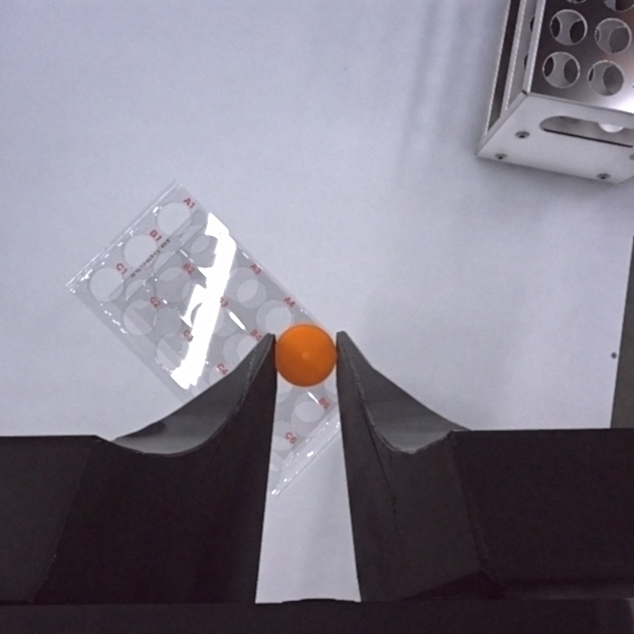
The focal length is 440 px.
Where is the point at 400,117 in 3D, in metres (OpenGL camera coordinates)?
(0.058, 0.138, -0.304)

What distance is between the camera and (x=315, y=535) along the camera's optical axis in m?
0.285

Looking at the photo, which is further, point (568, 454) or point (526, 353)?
point (526, 353)

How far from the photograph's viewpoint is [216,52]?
11.97 inches

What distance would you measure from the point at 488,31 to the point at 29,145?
325mm

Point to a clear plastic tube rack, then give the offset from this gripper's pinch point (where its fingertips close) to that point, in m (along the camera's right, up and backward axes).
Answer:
(202, 298), offset (-0.053, 0.013, -0.077)

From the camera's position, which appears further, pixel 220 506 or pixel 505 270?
pixel 505 270

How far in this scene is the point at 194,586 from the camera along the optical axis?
0.205ft

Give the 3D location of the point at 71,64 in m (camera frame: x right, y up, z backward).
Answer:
(-0.167, 0.172, -0.301)

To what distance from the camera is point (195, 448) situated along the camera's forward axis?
0.205 feet

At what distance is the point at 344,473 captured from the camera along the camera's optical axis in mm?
288

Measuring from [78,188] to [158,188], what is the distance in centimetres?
5.3

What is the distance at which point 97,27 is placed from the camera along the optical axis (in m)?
0.303

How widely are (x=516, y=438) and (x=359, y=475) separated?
67 mm

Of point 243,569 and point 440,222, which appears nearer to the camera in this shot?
point 243,569

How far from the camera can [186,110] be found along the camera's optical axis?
301 mm

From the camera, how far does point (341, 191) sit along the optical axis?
0.300 meters

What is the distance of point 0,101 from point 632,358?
1144 millimetres
